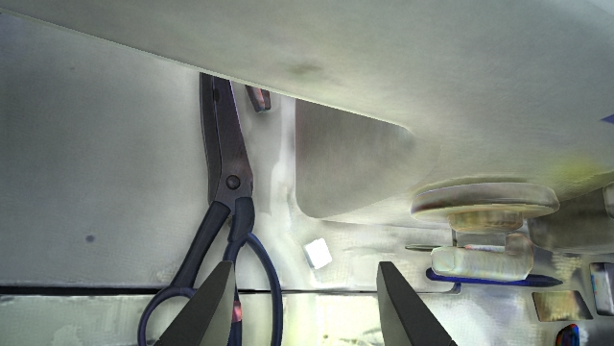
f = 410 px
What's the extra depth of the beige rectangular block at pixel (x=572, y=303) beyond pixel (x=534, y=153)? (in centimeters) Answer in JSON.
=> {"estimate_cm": 20.6}
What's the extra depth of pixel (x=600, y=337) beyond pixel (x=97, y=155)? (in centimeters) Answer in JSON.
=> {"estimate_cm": 15.9}
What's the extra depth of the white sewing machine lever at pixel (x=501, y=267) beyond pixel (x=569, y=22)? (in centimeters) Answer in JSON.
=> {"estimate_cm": 14.5}
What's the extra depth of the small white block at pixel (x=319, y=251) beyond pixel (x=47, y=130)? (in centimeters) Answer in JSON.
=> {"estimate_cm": 4.7}
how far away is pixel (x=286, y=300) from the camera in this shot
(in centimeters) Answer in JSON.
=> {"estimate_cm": 25.7}
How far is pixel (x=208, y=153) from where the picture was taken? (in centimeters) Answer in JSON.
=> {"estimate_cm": 25.2}
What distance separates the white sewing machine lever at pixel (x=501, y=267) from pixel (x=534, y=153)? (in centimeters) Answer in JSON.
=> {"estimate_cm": 9.4}
